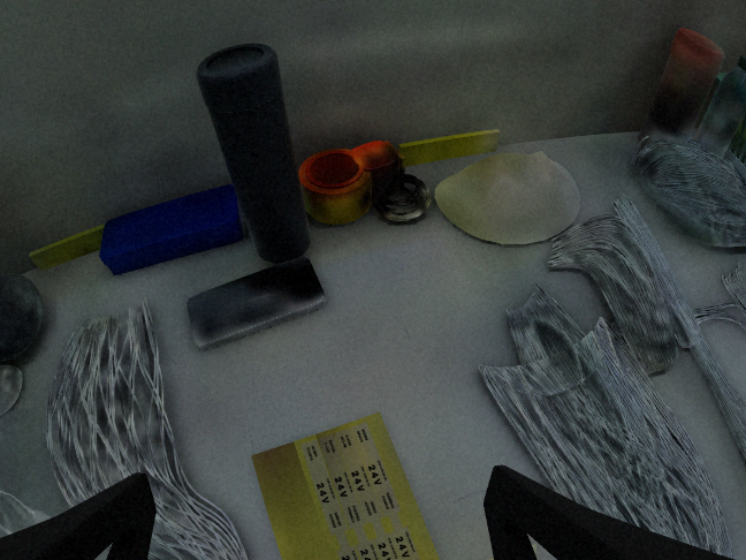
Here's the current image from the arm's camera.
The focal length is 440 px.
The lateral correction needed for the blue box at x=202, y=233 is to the left.
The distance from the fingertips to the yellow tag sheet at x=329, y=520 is 27 cm.
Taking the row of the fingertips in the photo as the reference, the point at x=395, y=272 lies above it.
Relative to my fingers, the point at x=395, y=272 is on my right.
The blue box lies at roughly 48 cm from the camera.
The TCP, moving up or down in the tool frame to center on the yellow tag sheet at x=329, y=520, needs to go 20 cm down.
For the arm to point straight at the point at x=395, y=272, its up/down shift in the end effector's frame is 4 cm down.
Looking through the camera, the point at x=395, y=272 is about 47 cm away.
